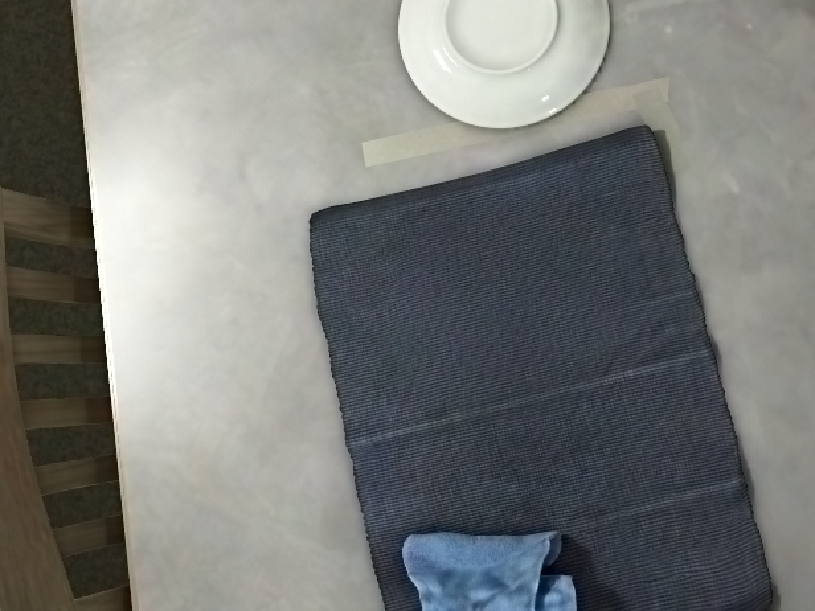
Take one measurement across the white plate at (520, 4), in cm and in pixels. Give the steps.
True size ≈ 19.6 cm
Edge pixels: (398, 25), (609, 25)
Size in pixels = 609 − 398 = 211 px
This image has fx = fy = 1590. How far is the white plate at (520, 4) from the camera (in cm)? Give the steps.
Depth = focal length × true size ÷ size in pixels = 1590 × 19.6 ÷ 211 = 147.7 cm
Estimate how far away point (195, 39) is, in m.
1.533
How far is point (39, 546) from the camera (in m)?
1.393
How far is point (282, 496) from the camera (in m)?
1.420
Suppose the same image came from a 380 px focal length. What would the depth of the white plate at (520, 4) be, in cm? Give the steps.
Depth = focal length × true size ÷ size in pixels = 380 × 19.6 ÷ 211 = 35.3 cm
